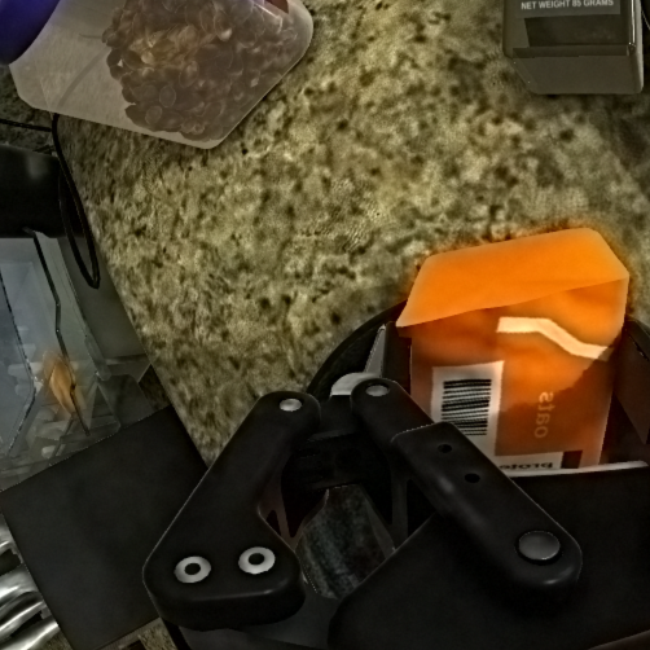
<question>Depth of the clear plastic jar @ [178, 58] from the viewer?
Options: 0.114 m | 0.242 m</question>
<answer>0.242 m</answer>
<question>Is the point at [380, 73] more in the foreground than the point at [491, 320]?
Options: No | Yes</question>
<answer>No</answer>
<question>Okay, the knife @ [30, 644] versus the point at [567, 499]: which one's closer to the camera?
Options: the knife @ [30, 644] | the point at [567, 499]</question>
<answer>the point at [567, 499]</answer>
